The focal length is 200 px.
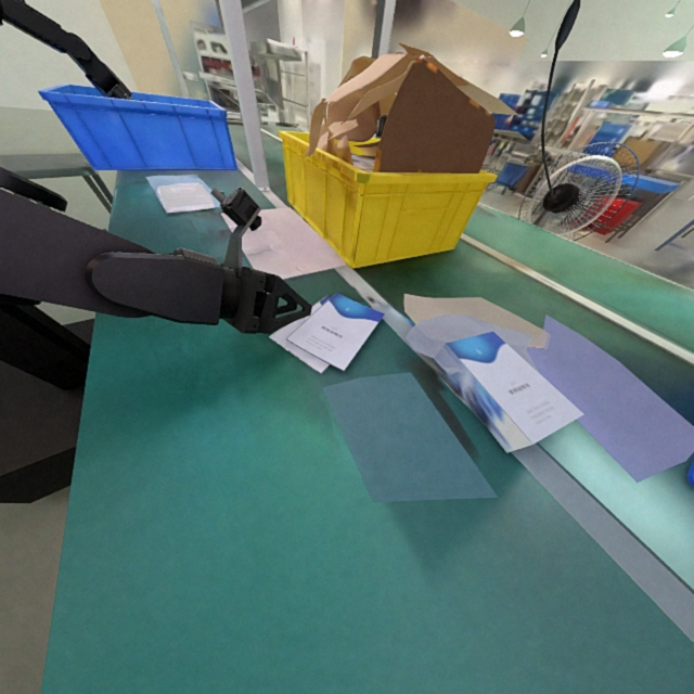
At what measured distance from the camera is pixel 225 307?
0.208 meters

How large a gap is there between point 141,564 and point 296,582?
12.0 cm

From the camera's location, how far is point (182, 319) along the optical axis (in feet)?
0.581

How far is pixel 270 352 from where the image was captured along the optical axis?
0.289 metres

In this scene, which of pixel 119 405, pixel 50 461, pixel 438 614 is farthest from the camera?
pixel 50 461

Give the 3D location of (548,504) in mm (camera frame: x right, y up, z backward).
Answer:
(206, -162, -207)

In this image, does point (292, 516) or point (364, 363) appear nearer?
point (292, 516)

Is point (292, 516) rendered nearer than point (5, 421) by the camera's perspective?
Yes

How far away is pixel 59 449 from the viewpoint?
589 millimetres

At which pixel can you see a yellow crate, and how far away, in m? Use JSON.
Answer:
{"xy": [365, 223], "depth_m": 0.393}

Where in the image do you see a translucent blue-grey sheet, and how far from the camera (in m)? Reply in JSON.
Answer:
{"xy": [409, 433], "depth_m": 0.234}

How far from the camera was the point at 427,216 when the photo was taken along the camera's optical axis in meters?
0.450

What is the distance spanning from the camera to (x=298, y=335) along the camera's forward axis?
302 mm

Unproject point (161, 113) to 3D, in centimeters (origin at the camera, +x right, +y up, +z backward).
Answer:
(-61.4, 77.1, -66.7)

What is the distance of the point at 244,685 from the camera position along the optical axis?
0.129 m

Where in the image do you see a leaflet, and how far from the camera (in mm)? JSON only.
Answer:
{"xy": [326, 342], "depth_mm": 301}

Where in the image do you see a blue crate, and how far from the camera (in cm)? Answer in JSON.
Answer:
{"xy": [95, 116], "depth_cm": 61.7}

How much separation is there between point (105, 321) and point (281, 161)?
1193mm

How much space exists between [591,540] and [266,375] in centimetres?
37.7

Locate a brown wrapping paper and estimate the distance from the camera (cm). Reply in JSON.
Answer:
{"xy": [442, 112], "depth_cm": 31.3}

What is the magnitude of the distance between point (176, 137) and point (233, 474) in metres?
1.124

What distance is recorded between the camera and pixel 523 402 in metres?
0.237
